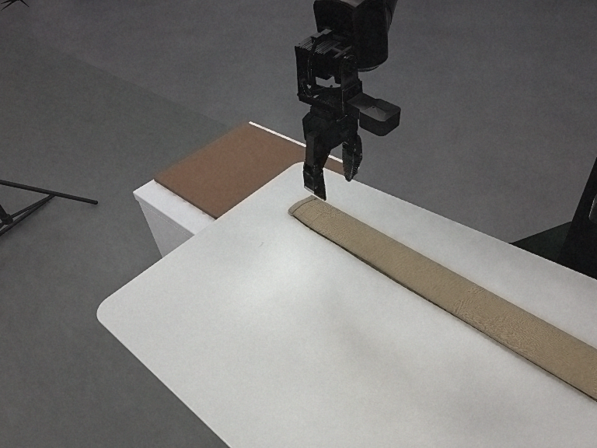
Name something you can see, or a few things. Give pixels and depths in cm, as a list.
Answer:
- black tripod stand (3,217): 219.6 cm
- long tan cloth (467,300): 78.1 cm

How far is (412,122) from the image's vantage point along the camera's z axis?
8.882ft

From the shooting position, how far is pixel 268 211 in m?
1.028

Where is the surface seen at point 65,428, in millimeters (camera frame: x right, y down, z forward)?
(-764, 670, 1531)

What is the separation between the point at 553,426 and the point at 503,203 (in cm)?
164.9

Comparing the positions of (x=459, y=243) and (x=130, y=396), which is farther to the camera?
(x=130, y=396)

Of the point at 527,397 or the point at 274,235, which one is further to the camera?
the point at 274,235

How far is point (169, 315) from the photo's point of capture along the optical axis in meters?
0.834

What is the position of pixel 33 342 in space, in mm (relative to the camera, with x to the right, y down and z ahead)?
(-1023, 458, 1801)

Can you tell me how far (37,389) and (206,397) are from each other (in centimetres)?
126.4

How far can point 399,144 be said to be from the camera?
8.383ft

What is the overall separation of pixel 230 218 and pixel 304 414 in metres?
0.476

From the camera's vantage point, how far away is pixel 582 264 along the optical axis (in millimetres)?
1282

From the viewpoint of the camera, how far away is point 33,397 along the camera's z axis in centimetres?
162.7

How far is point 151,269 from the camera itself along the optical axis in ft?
3.035

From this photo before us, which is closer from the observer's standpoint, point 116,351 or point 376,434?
point 376,434

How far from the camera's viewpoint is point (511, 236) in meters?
1.970

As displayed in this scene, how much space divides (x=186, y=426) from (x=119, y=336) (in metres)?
0.824
